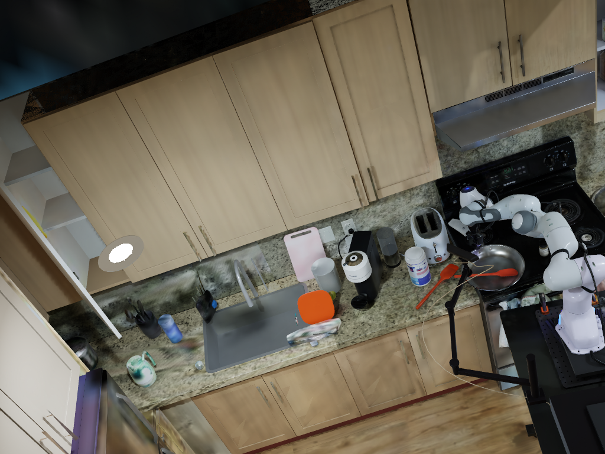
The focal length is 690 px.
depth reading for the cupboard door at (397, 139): 318 centimeters
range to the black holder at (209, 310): 391 centimeters
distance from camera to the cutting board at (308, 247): 386 centimeters
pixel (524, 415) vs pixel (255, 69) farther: Pixel (524, 415)
